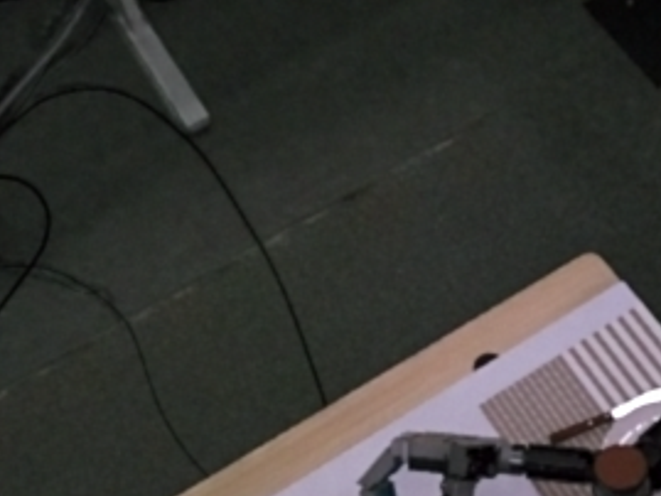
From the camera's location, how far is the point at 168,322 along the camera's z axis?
318.5 cm

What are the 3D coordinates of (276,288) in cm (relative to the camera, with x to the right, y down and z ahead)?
(-11.6, 8.8, 319.2)

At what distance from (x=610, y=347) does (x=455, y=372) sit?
23.9 cm

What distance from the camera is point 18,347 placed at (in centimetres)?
320.7

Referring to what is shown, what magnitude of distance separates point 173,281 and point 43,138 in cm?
52.9

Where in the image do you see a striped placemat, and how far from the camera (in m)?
[568, 379], 2.196 m

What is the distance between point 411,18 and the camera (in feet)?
11.612

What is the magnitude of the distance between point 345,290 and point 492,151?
47.4cm

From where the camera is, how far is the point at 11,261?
3329mm

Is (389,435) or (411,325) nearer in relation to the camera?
(389,435)

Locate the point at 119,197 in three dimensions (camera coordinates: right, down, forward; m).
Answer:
(-0.474, -0.112, 3.380)

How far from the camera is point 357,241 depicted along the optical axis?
3.225m

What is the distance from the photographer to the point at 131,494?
9.784 ft

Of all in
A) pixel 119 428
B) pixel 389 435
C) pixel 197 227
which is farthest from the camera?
pixel 197 227

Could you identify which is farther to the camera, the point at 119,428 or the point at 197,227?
the point at 197,227

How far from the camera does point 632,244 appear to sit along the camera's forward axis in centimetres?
312.1

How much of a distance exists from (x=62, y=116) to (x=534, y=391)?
5.606 ft

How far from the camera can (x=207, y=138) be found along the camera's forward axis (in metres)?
3.434
